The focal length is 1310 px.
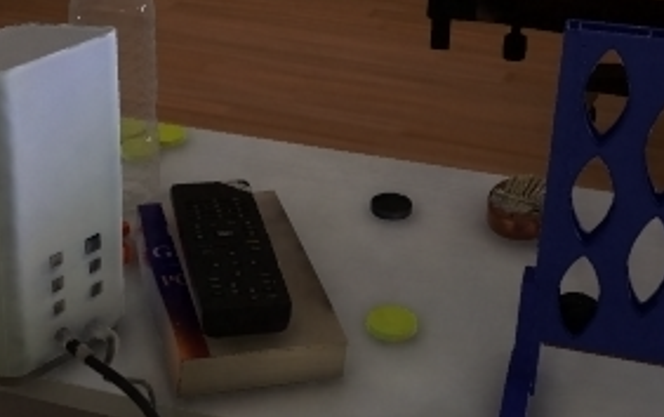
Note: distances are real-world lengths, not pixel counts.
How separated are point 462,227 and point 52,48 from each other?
379 mm

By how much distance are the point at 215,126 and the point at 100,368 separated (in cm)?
170.0

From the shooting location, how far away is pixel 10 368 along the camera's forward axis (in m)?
0.796

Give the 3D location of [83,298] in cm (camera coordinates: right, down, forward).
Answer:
(-15.5, 5.6, 81.7)

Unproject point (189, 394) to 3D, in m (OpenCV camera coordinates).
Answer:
(-0.087, 0.114, 0.809)

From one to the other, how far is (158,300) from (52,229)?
4.36 inches

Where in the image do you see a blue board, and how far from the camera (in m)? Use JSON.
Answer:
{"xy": [620, 319], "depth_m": 0.770}

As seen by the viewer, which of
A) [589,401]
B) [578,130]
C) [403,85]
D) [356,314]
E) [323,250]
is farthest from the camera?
[403,85]

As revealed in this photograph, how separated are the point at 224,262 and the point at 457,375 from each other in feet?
0.531

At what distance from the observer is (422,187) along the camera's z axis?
104.8 cm

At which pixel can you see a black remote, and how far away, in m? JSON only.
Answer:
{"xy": [241, 250], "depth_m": 0.857}

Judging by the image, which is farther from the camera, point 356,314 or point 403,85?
point 403,85

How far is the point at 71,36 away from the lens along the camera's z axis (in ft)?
2.500

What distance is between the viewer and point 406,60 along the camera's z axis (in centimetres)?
274.6

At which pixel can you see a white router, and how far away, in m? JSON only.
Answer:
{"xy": [17, 194], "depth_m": 0.740}

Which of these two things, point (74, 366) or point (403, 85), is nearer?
point (74, 366)

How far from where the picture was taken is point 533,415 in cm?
81.2

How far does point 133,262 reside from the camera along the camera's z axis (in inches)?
36.90

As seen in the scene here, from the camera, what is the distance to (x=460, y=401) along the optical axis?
0.820 m

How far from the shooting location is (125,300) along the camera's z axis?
89.6 centimetres
